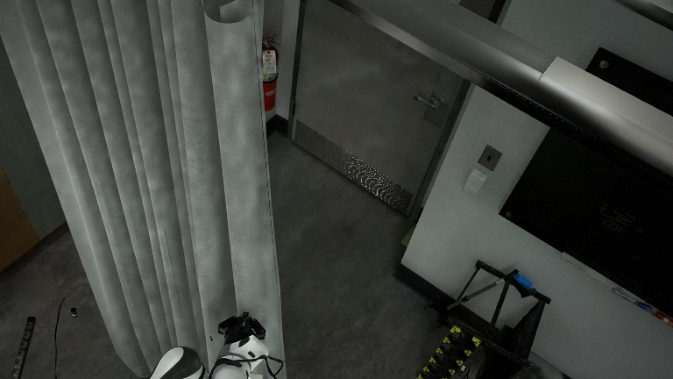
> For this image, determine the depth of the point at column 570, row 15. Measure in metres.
Approx. 1.82 meters
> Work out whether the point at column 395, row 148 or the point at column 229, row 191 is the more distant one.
The point at column 395, row 148
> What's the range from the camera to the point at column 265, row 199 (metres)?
Approx. 1.29 meters
